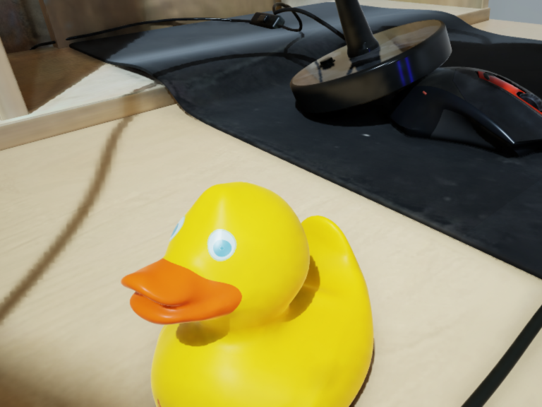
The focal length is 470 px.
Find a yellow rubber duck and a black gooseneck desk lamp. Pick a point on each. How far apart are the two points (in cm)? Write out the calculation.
Yellow rubber duck: at (300, 327), depth ≈ 13.2 cm
Black gooseneck desk lamp: at (365, 73), depth ≈ 29.5 cm
Offset across the image ≈ 11.9 cm
Depth offset = 29.5 - 13.2 = 16.3 cm
Straight-line distance = sqrt(offset across the image^2 + depth offset^2) = sqrt(11.9^2 + 16.3^2) = 20.2 cm
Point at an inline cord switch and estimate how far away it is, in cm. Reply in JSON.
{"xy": [269, 18], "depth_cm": 57.6}
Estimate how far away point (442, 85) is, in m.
0.292
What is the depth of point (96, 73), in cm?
42.3
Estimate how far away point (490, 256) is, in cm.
20.2
